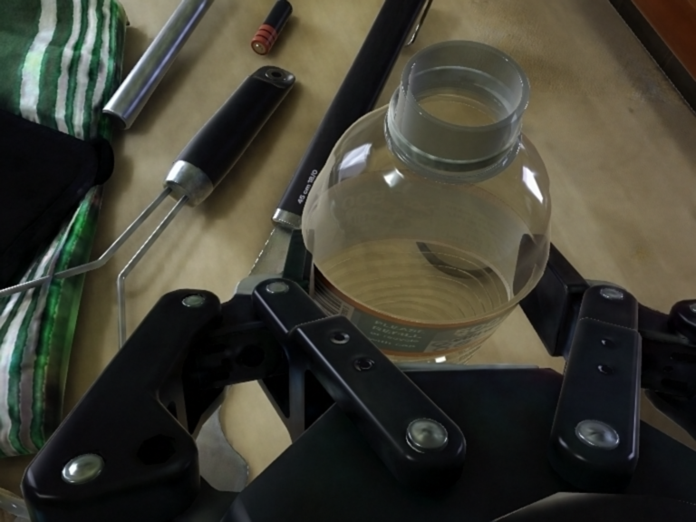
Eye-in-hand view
Operator: Which of the plastic water bottle @ (440, 217) and the spatula @ (130, 98) is at the greater distance from the camera?
Robot: the spatula
Operator: Depth ordering question: the spot at pixel (598, 287) in front of the potato masher @ (261, 101) relative to the camera?
Robot: yes
Operator: Checking: how far is the spot at pixel (200, 112) from my camera right now in cm? No need to be exact. Spell it out.
Robot: thirty-eight centimetres
